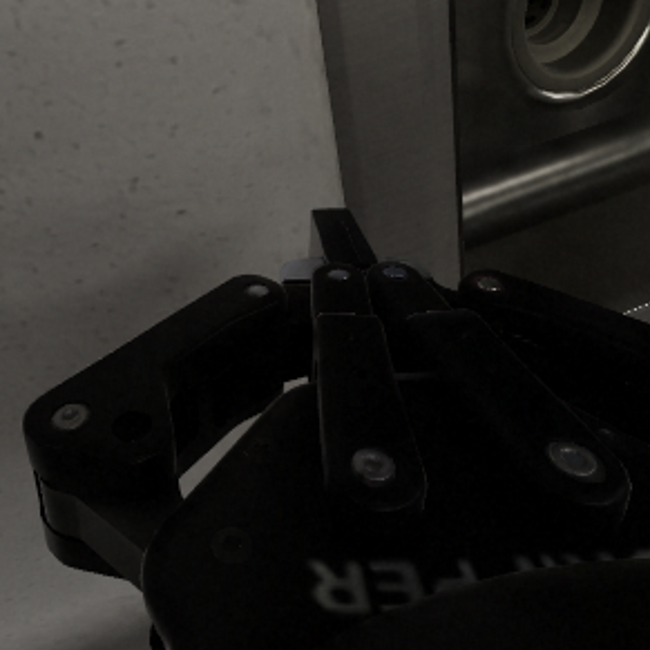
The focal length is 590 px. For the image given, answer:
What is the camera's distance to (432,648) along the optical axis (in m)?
0.047

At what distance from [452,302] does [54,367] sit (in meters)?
0.159

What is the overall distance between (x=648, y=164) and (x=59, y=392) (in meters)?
0.463

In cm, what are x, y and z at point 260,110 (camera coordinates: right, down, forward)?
(-2.3, -7.7, 19.8)

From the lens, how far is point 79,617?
30.6 centimetres

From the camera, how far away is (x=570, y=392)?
126 millimetres

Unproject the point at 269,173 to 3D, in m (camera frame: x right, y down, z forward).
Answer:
(-0.022, -0.058, 0.213)

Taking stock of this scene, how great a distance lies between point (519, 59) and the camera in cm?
38.4

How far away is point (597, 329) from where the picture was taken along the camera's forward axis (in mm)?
119

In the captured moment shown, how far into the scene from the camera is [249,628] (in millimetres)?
69

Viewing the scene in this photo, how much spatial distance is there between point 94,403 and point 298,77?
0.486ft

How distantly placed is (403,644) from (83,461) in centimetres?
5.4

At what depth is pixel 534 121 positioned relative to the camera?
0.413 meters

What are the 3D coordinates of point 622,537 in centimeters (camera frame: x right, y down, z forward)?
(3.5, 2.4, 8.5)

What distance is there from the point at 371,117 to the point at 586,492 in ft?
0.538

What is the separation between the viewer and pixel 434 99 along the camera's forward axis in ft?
0.743

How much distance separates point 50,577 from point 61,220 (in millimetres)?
181

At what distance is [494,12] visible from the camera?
355 mm
